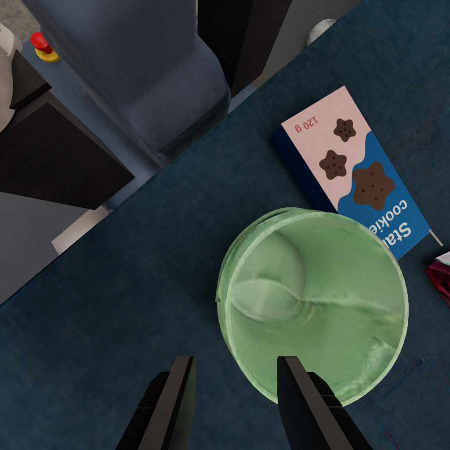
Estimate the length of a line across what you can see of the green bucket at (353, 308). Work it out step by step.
True size ≈ 15.2 cm
Edge pixels: (217, 303), (408, 310)
Size in pixels = √((408 − 217)² + (310 − 303)²) = 191 px
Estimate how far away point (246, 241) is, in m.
0.154
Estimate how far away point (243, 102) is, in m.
0.262
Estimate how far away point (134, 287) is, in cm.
23.6
